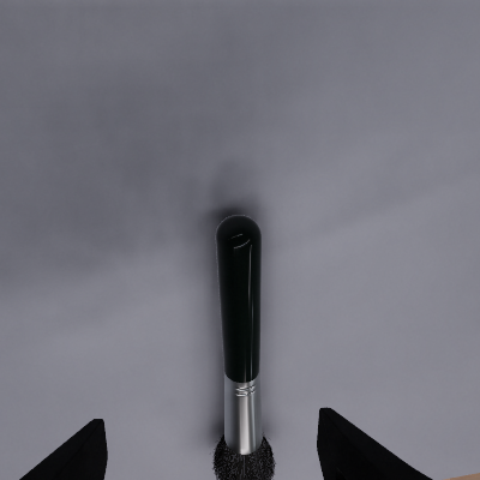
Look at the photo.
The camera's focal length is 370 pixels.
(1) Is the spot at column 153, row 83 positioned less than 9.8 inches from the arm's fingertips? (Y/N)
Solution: Y
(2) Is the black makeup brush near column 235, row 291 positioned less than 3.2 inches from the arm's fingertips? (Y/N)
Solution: Y
